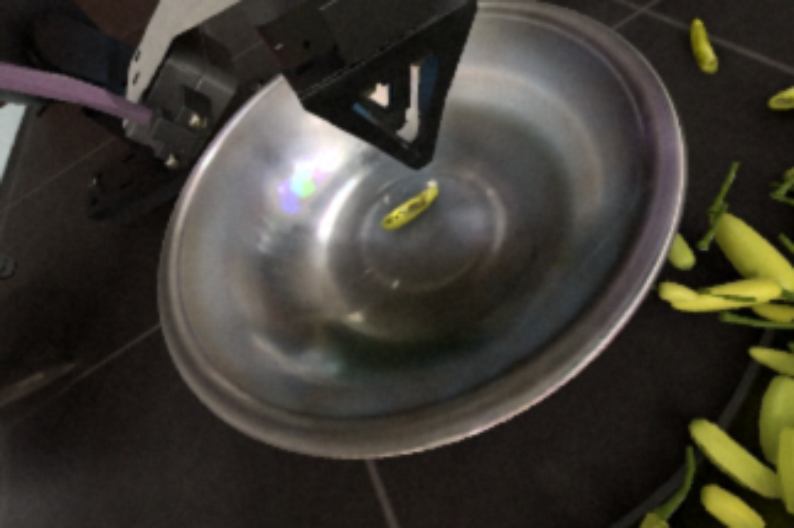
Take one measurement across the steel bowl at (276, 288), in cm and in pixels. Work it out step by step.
Real span ≈ 24.7 cm
Edges: (164, 335), (685, 136)
Apparent span = √((685 - 164)² + (335 - 136)²) = 558 px
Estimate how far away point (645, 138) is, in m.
0.157
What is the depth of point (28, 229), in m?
0.444
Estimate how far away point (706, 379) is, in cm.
17.1
